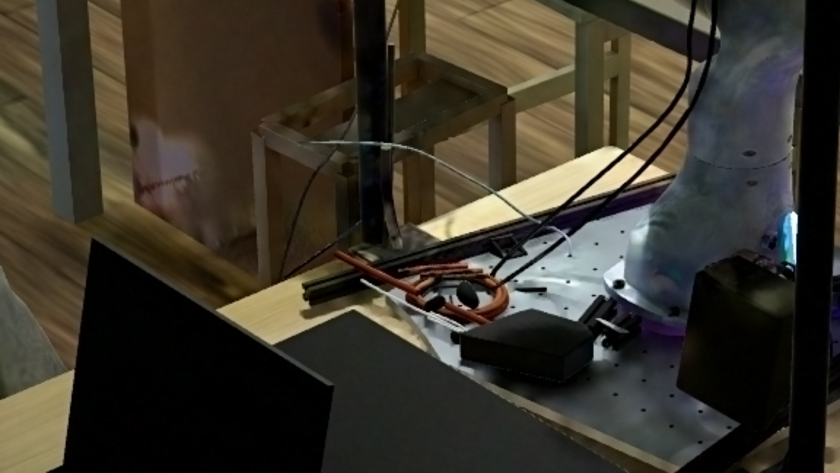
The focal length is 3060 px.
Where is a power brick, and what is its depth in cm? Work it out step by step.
Position in the image: (511, 339)
Edge pixels: (473, 328), (593, 356)
Apparent span = √((593 − 473)² + (356 − 328)²) = 123 px
Actual span ≈ 12.6 cm
Distance = focal length × actual span ÷ apparent span = 3060 × 12.6 ÷ 123 = 313.5 cm
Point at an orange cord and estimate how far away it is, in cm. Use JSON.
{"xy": [449, 272], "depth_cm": 328.0}
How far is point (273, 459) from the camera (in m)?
2.729
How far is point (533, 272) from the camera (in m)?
3.312
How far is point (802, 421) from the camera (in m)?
2.876
